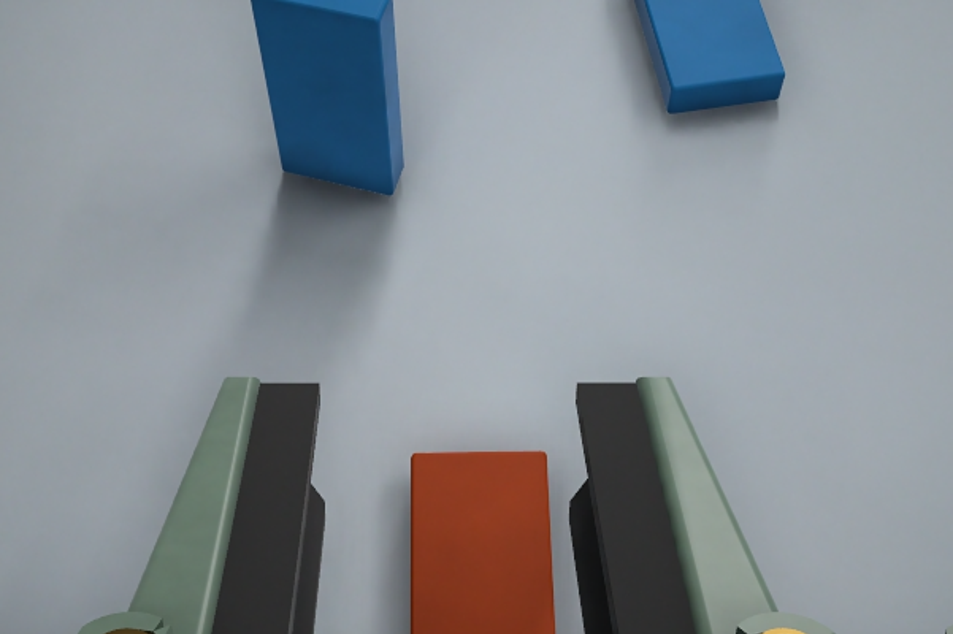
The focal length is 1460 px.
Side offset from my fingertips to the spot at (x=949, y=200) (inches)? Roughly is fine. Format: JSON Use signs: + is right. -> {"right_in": 3}
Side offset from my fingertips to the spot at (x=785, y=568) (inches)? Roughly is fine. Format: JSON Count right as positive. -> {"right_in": 2}
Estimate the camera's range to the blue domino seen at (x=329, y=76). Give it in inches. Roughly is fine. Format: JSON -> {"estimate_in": 9}
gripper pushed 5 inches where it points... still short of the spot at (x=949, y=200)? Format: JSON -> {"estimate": false}
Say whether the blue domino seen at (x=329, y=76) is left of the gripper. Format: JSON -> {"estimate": true}
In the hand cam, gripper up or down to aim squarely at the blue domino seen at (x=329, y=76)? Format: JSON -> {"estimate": "up"}
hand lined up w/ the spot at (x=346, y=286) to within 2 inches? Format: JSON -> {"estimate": true}
